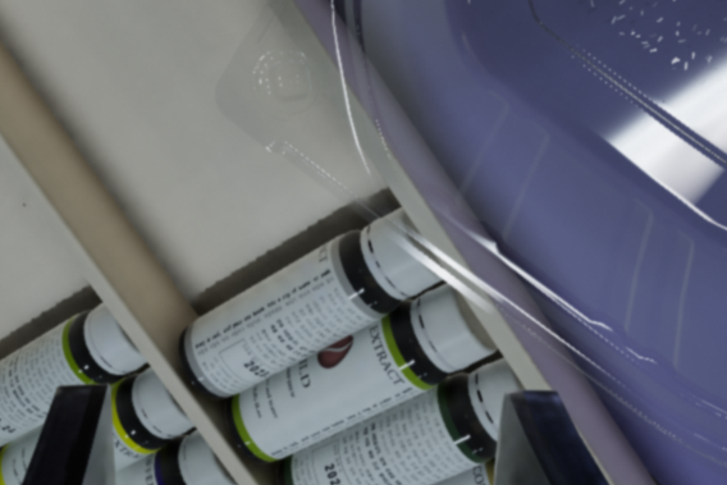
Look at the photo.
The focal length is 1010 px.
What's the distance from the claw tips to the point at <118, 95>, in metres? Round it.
0.16 m

